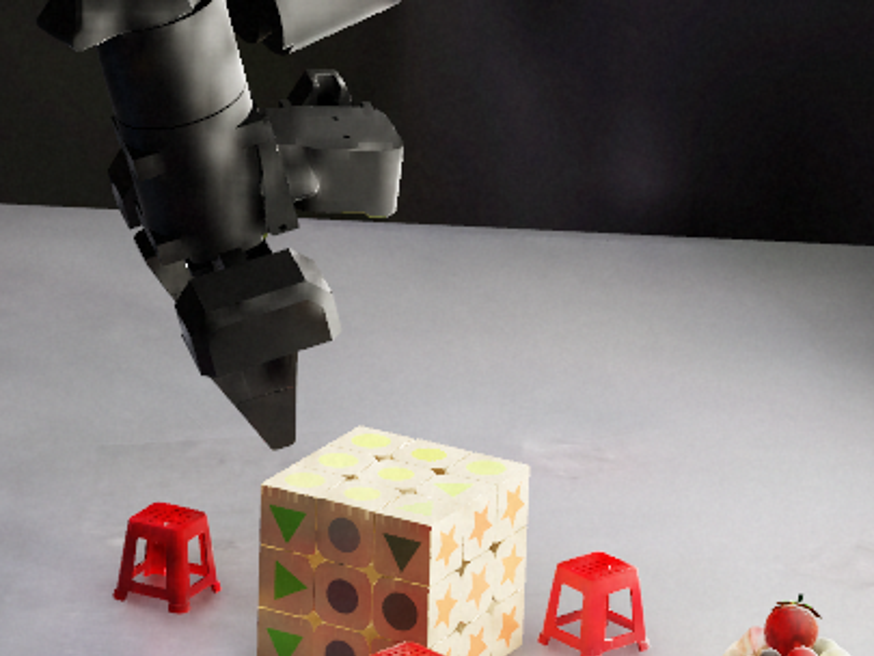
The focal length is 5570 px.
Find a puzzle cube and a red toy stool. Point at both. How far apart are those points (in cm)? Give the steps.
Puzzle cube: pixel (372, 521), depth ~ 243.3 cm
Red toy stool: pixel (158, 523), depth ~ 254.4 cm
Difference in the image plane ~ 10.1 cm
Depth difference = 254.4 - 243.3 = 11.1 cm
Total distance = sqrt(difference in the image plane**2 + depth difference**2) = sqrt(10.1**2 + 11.1**2) = 15.0 cm
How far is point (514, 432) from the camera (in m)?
2.772
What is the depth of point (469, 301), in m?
2.948
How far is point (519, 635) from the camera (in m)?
2.519
